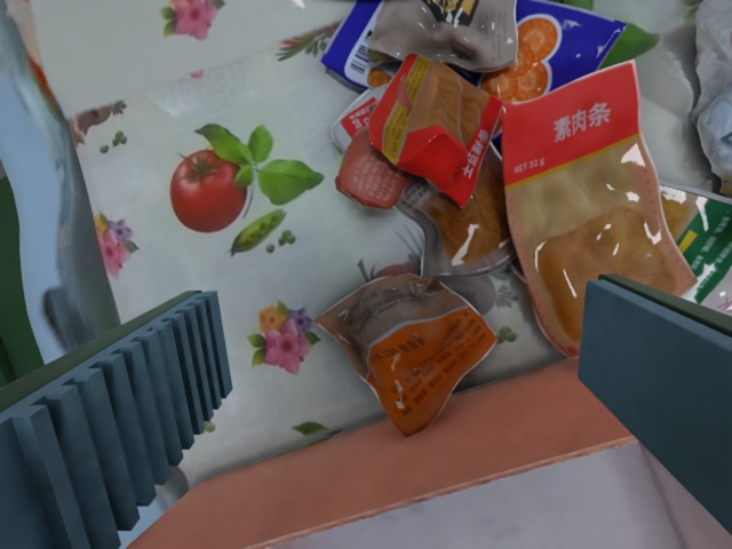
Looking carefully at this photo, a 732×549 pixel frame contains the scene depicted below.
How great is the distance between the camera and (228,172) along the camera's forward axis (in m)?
0.290

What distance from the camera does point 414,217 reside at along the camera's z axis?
26.6 cm

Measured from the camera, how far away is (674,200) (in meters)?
0.226

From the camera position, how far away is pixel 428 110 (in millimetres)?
204

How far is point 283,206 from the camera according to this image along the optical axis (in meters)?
0.282

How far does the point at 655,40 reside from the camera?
23.3 centimetres

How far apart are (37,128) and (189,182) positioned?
17.6cm

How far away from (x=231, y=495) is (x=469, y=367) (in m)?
0.175

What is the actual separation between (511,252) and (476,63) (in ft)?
0.384

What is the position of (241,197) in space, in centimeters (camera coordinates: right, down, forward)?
(-9.7, -6.0, 28.8)

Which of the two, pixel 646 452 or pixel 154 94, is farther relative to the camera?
pixel 154 94

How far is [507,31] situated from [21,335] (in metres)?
0.803

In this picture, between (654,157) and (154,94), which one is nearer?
(654,157)

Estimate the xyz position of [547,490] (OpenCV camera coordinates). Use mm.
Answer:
(123, 146, 250)

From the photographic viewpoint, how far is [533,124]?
19.5 centimetres

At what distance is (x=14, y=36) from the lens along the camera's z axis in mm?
310

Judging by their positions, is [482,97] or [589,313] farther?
[482,97]
